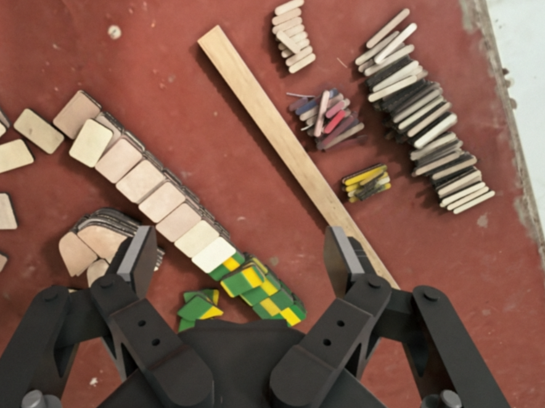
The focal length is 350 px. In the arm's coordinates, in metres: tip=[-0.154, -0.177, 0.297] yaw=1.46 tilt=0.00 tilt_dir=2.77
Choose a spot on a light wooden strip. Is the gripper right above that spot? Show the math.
Light wooden strip: at (337, 215)
Spot straight below the gripper: (239, 123)
Error right in the image ≈ 0.114 m
Error up in the image ≈ -0.108 m
Image right, in the arm's axes = (cos(yaw), sin(yaw)) = (cos(1.46), sin(1.46)) = (0.111, 0.994)
Image up, in the arm's axes = (-sin(yaw), cos(yaw)) = (-0.994, 0.111)
Move = error right × image right + error up × image up = 0.114 × (0.111, 0.994) + (-0.108) × (-0.994, 0.111) = (0.120, 0.101) m
Goal = tip + move = (-0.154, -0.177) + (0.120, 0.101) = (-0.034, -0.076) m
Length of the move = √(0.120² + 0.101²) = 0.157 m
Lined up (within 0.02 m)? 0.157 ≥ 0.02, so no
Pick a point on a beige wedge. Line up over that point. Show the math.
Beige wedge: at (100, 237)
Spot straight below the gripper: (239, 123)
Error right in the image ≈ -0.151 m
Error up in the image ≈ -0.114 m
Image right, in the arm's axes = (cos(yaw), sin(yaw)) = (cos(1.46), sin(1.46)) = (0.111, 0.994)
Image up, in the arm's axes = (-sin(yaw), cos(yaw)) = (-0.994, 0.111)
Move = error right × image right + error up × image up = -0.151 × (0.111, 0.994) + (-0.114) × (-0.994, 0.111) = (0.097, -0.163) m
Goal = tip + move = (-0.154, -0.177) + (0.097, -0.163) = (-0.057, -0.340) m
Length of the move = √(0.097² + (-0.163)²) = 0.190 m
Already lined up (within 0.02 m)? 0.190 ≥ 0.02, so no
